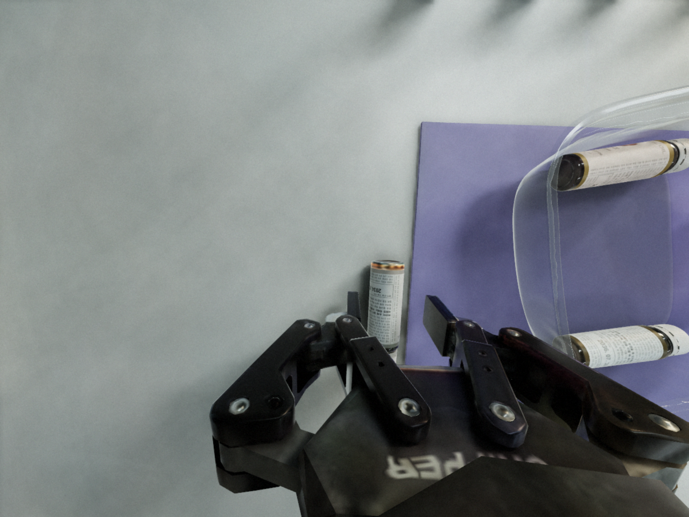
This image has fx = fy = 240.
[request] Left or right of the gripper: the white bottle @ (596, 170)? Answer in JSON.
[reply] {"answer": "right"}
[request] Gripper tips nearest to the spot at pixel (155, 382) or the spot at pixel (12, 7)? Answer in JSON.
[reply] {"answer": "spot at pixel (155, 382)"}
[request] Compute the distance along the gripper's forward axis from the finger tips to the white bottle @ (596, 170). I need it in mm. Answer in JSON.
[reply] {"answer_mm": 8}
[request] For the TCP to reach the spot at pixel (517, 64), what translation is needed in the TCP frame, in mm? Answer in JSON. Use signs: + is right and up and forward.
[reply] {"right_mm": 90, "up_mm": 162, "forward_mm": 48}
